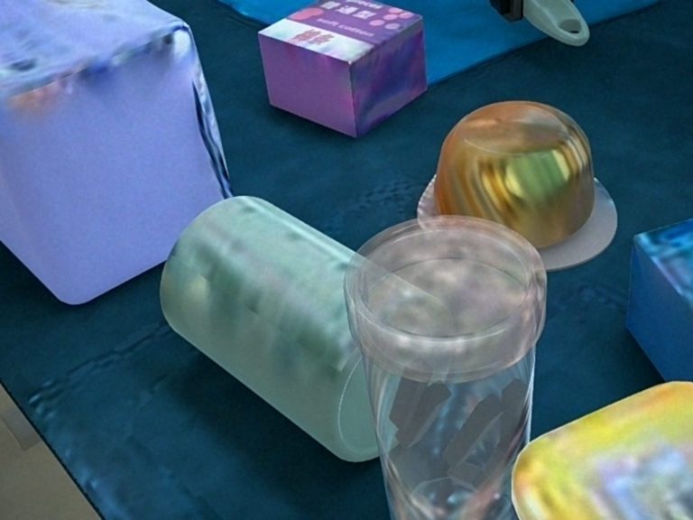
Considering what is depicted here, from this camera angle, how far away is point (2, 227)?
17.11 inches

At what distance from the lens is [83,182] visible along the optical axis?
0.390m

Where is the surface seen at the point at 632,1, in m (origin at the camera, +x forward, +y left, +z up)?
(0.591, -0.182, 0.164)

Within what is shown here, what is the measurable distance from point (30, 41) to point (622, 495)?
0.959 ft

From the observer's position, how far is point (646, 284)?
347mm

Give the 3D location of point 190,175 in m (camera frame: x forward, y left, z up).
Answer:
(0.422, 0.070, 0.038)

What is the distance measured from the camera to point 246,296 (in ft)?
1.087

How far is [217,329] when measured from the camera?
341 mm

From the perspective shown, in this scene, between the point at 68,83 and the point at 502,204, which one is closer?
the point at 68,83

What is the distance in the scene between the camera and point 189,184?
425mm

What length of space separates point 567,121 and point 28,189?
233mm

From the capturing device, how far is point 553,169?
1.308 feet

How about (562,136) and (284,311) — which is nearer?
(284,311)

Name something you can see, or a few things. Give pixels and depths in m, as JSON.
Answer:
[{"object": "lint roller", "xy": [554, 16], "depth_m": 0.538}, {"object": "small purple box", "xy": [377, 57], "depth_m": 0.497}]

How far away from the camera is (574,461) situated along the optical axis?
0.260 metres

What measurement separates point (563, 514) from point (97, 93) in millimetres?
246

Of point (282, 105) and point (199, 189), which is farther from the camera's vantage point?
point (282, 105)

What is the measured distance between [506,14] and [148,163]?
26.1 cm
